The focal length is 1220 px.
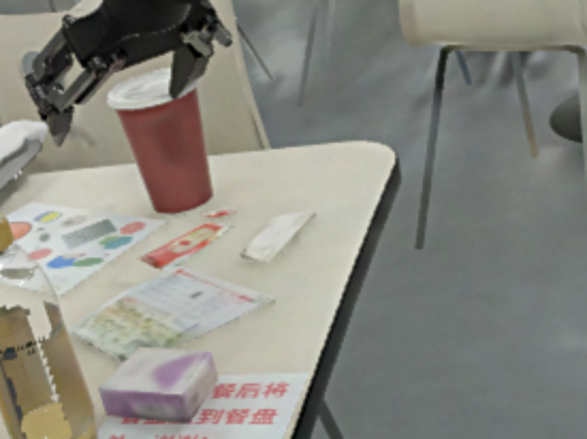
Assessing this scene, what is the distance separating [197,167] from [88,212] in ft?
0.446

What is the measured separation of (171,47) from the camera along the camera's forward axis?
0.735m

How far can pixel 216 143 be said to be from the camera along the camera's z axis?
1614mm

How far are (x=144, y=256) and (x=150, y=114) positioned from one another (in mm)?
134

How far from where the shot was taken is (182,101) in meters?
1.130

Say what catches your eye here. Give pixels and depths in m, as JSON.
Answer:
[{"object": "small red packet", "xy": [173, 256], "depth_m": 1.080}, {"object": "flat rectangular packet", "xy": [197, 310], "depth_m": 0.978}]

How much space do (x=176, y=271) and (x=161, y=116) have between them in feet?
0.531

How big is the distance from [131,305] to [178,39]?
1.090ft

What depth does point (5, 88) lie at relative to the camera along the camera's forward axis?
1.605 metres

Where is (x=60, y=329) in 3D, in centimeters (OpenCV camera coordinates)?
(-15.1, 7.2, 78.4)

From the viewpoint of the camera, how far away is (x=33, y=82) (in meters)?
0.714

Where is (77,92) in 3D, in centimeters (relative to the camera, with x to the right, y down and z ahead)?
(-12.6, -7.4, 70.1)

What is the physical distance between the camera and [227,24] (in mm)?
1555

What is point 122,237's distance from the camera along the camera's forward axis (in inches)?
45.09

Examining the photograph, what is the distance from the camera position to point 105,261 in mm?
1105
